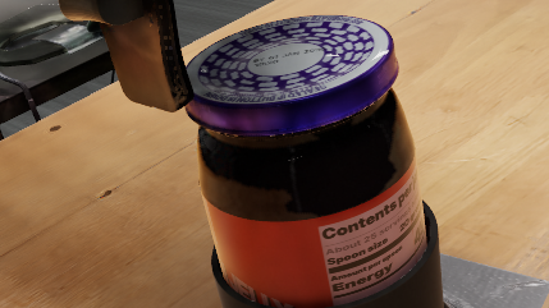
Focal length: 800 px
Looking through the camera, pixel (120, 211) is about 0.45 meters away.
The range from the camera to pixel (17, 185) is 0.51 meters.
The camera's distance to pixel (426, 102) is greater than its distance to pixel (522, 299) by 0.17 meters.
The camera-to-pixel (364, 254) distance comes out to 0.24 meters.
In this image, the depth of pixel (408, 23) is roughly 0.61 meters.
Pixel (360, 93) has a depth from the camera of 0.22 meters.
